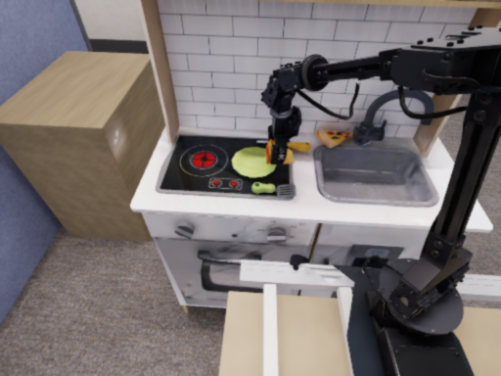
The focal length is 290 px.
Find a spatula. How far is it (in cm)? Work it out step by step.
Location: (268, 187)
Opposite edges: (251, 189), (296, 191)
Size in pixels = sqrt((296 - 251)^2 + (191 - 189)^2) = 45 px
Real size: about 8.9 cm
Depth = focal length * real size / size in pixels = 290 * 8.9 / 45 = 57.4 cm
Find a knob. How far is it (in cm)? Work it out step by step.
Location: (185, 228)
Opposite edges: (175, 225), (193, 232)
Size in pixels = sqrt((193 - 175)^2 + (232 - 225)^2) = 19 px
Real size: about 3.9 cm
Depth = focal length * real size / size in pixels = 290 * 3.9 / 19 = 59.5 cm
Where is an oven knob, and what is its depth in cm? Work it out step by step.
Location: (272, 232)
Opposite edges: (267, 234), (286, 234)
Size in pixels = 286 - 267 = 19 px
Real size: about 3.8 cm
Depth = focal length * real size / size in pixels = 290 * 3.8 / 19 = 58.0 cm
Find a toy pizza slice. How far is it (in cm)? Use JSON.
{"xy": [328, 138], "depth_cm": 68.8}
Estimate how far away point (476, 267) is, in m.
1.107
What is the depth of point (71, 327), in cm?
94.4
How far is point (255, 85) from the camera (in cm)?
65.7
